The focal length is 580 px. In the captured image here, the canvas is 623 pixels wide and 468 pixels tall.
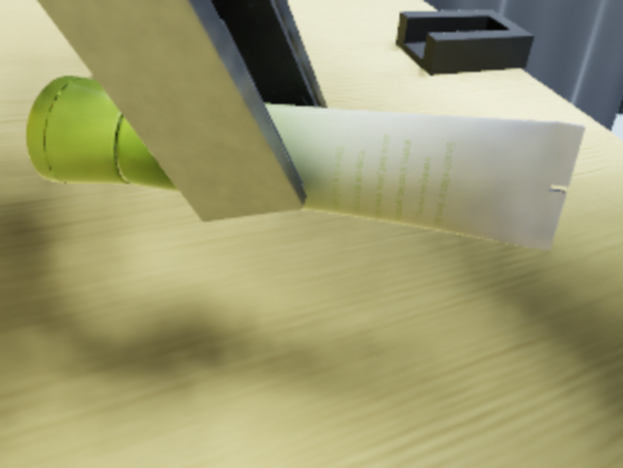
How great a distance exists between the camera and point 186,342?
19.1cm

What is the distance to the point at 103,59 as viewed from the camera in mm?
111

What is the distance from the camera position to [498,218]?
139 millimetres

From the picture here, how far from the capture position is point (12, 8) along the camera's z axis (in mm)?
392

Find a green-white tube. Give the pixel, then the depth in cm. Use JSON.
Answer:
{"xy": [377, 167], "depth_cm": 13.2}

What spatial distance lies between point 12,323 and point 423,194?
5.16 inches

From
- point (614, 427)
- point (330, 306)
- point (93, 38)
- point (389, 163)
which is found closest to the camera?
point (93, 38)

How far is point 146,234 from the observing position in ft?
0.750

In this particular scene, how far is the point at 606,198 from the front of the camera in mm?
255

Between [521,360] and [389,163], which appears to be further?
[521,360]

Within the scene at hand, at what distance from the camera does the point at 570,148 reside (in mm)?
125

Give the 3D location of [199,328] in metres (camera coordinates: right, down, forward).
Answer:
(-0.031, 0.027, 0.195)

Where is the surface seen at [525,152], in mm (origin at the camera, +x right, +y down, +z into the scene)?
(51, -19, 127)

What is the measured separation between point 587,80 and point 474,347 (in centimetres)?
150.5

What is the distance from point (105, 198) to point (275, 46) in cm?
13.1

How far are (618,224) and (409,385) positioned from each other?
0.133 metres

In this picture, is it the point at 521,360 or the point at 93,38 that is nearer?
the point at 93,38

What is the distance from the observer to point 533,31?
1246 mm
